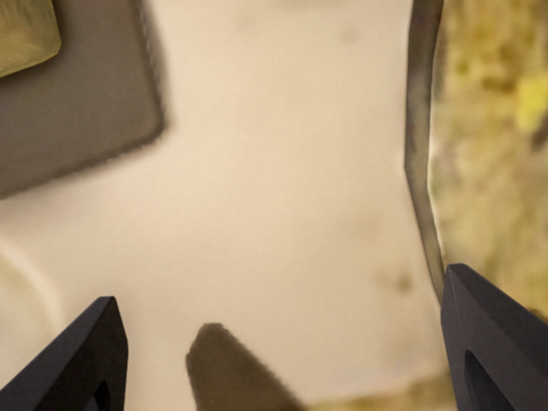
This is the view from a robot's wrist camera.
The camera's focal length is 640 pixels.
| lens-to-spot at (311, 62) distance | 5 inches |
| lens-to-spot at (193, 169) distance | 5 inches |
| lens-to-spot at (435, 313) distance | 5 inches |
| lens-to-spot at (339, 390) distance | 6 inches |
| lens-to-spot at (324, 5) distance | 5 inches |
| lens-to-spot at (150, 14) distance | 5 inches |
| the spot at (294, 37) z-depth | 5 inches |
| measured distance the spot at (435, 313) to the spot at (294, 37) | 3 inches |
